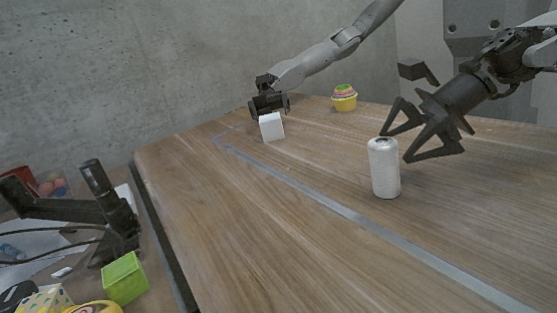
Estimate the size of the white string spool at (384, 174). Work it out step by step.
Physical span ≈ 11.0 cm
Edge pixels: (382, 136), (386, 199)
Span in the image = √((386 - 382)² + (199 - 136)²) = 63 px
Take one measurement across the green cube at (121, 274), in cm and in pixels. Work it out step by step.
Physical span ≈ 7.2 cm
Edge pixels: (114, 261), (135, 298)
Span in the image = √((135 - 114)² + (298 - 261)²) = 43 px
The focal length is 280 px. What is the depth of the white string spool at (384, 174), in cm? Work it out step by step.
Distance from the camera = focal length · physical span / span in the image = 280 · 11.0 / 63 = 48.9 cm
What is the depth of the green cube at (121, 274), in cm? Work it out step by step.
Distance from the camera = focal length · physical span / span in the image = 280 · 7.2 / 43 = 46.9 cm
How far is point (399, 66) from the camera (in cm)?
44.1
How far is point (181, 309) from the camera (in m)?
0.430
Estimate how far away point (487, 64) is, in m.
0.935
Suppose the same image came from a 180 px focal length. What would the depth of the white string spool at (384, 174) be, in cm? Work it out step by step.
Distance from the camera = focal length · physical span / span in the image = 180 · 11.0 / 63 = 31.4 cm
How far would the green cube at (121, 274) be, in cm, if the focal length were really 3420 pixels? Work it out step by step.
Distance from the camera = focal length · physical span / span in the image = 3420 · 7.2 / 43 = 572.7 cm
